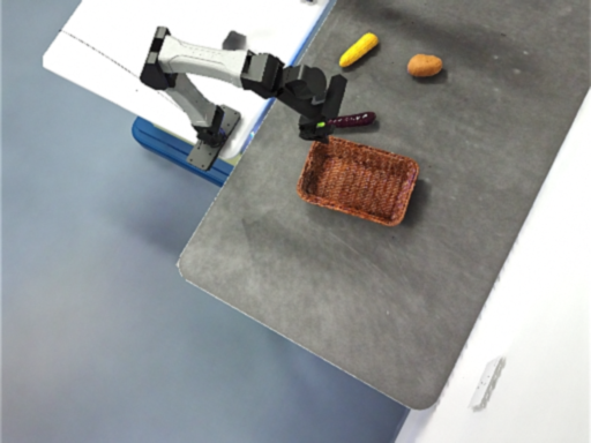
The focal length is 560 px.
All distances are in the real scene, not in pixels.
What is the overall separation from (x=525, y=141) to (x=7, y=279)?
2101 millimetres

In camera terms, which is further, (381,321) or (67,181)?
(67,181)

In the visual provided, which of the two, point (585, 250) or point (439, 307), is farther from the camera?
point (439, 307)

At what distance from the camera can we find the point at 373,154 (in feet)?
4.91

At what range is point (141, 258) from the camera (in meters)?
2.35

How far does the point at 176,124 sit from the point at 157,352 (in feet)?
3.33

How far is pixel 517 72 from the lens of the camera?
1570mm

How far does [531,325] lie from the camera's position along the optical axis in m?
0.80

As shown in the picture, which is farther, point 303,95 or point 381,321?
point 381,321

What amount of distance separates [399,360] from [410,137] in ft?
1.97

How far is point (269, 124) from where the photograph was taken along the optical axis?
1621mm

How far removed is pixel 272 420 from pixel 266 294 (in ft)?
2.74

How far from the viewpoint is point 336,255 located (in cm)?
148.7

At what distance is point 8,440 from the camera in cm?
221.0

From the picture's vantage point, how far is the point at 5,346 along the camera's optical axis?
232.0 cm

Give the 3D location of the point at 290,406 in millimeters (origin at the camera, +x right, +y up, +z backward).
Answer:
(-19, -695, -2114)

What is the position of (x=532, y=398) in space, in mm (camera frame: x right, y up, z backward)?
(260, -194, -618)
